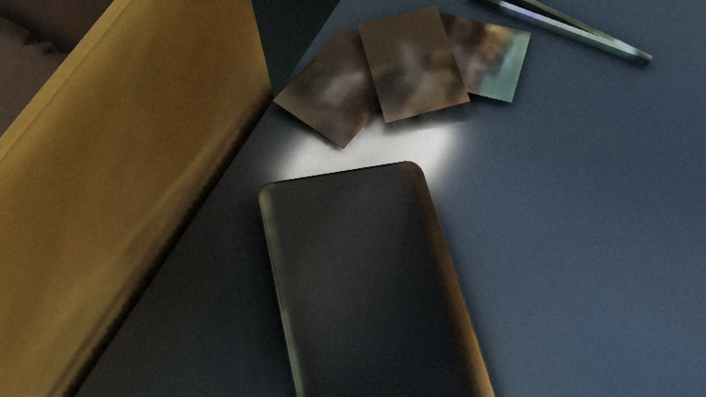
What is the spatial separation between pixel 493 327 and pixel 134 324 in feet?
0.514

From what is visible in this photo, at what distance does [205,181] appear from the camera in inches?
13.84

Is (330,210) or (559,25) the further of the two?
(559,25)

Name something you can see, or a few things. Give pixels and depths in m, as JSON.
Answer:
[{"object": "brown flat rectangle", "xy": [407, 56], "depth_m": 0.358}, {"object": "black phone", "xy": [352, 260], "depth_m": 0.309}]

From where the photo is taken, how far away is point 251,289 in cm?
31.6

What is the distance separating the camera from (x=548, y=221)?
0.330 metres

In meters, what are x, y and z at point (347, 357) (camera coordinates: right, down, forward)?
(-0.002, 0.065, 0.288)

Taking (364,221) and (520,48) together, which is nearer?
(364,221)

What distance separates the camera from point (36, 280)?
256mm

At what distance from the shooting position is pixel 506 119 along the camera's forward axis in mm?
355

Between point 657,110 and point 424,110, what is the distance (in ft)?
0.391

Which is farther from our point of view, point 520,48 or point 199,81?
point 520,48

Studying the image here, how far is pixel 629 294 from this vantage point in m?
0.314

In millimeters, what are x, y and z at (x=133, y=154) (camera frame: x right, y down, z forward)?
(-87, -17, 282)

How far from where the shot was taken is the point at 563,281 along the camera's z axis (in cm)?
31.7

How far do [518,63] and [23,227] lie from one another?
0.247 meters

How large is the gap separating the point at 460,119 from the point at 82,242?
7.37 inches

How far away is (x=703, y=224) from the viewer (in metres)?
0.329
